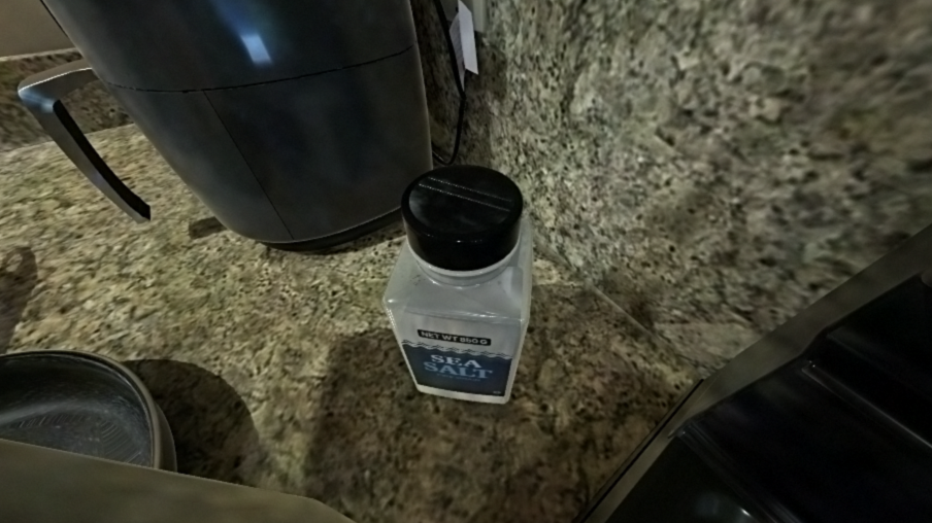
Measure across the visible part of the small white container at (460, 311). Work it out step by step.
True size ≈ 7.0 cm
Edges: (382, 305), (529, 311)
Size in the image = √((529 - 382)² + (311 - 305)²) = 147 px
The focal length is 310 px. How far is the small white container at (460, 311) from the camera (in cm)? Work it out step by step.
Depth = focal length · true size / size in the image = 310 · 7.0 / 147 = 14.8 cm
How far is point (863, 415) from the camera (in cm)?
10.6
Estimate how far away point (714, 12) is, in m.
0.151
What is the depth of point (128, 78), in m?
0.202
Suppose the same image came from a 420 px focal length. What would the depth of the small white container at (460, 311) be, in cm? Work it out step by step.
Depth = focal length · true size / size in the image = 420 · 7.0 / 147 = 20.0 cm
